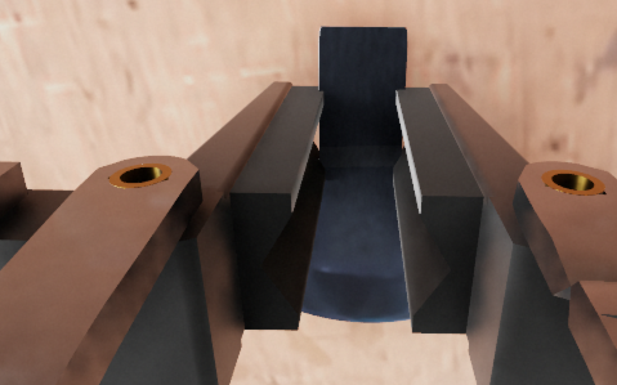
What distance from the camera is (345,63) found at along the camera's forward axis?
9.9 cm

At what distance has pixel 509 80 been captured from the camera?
0.363 feet

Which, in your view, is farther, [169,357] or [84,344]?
[169,357]

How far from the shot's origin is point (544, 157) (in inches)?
4.66

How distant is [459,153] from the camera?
6.7 centimetres

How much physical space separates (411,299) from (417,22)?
7.0cm

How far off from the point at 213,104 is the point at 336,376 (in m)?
0.098

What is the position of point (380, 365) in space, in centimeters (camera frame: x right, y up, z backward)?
(2.4, -5.7, -15.7)

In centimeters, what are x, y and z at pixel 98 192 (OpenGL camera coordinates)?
(-2.0, 0.0, -4.7)

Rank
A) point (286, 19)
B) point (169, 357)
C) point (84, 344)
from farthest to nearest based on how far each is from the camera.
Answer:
point (286, 19) → point (169, 357) → point (84, 344)

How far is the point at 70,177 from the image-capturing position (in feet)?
0.451

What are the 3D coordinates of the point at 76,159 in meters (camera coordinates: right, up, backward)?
(-0.062, 0.010, -0.135)

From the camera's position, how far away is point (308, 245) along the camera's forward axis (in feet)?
0.264

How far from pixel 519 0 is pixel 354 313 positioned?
9.1 cm

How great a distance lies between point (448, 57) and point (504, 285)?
77 mm

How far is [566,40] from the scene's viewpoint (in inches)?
4.13

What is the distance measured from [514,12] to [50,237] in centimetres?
10.4

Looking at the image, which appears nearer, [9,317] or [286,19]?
[9,317]

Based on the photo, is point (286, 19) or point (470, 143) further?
point (286, 19)

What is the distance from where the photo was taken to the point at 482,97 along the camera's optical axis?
11.3 centimetres

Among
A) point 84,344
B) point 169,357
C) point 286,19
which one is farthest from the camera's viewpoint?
point 286,19

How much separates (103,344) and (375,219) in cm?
8.9

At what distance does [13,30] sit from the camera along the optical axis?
12.0 centimetres
